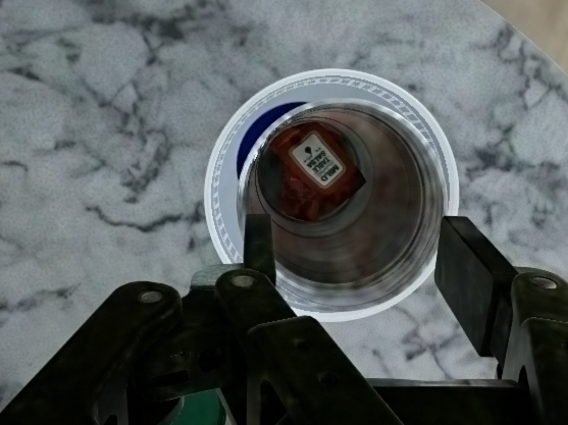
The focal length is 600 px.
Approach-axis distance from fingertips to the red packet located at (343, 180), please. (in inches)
roughly 7.7 inches
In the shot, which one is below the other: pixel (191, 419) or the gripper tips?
pixel (191, 419)
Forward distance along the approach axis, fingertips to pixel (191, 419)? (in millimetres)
roughly 189 millimetres
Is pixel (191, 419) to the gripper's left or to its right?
left
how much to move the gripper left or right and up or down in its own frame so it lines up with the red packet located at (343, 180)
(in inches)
1.2 inches right / 2.0 inches down
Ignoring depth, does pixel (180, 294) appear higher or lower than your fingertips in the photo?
lower
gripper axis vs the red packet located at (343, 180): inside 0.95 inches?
nope
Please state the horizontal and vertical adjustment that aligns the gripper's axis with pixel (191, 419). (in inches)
2.8 inches left / 8.9 inches down
